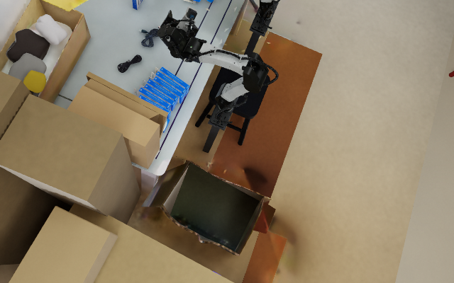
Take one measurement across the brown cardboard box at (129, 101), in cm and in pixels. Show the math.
Real size ≈ 32.7 cm
Edges: (88, 72), (164, 126)
Apparent size = sqrt((164 - 88)^2 + (126 - 72)^2) = 93 px
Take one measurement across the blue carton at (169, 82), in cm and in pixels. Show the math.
Real size ≈ 17.5 cm
Edges: (151, 72), (185, 92)
Apparent size = sqrt((185 - 151)^2 + (92 - 72)^2) = 39 px
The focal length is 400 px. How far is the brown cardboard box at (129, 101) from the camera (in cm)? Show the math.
Distance = focal length * real size / apparent size = 400 * 32.7 / 93 = 140.6 cm
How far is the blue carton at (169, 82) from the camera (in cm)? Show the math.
Distance = focal length * real size / apparent size = 400 * 17.5 / 39 = 179.5 cm
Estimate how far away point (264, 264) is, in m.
2.37
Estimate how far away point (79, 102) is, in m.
1.34
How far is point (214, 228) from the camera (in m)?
2.38
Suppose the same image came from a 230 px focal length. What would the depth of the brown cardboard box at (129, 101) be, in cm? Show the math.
Distance = focal length * real size / apparent size = 230 * 32.7 / 93 = 80.9 cm
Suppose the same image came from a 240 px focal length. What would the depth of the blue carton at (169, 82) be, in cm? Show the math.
Distance = focal length * real size / apparent size = 240 * 17.5 / 39 = 107.7 cm
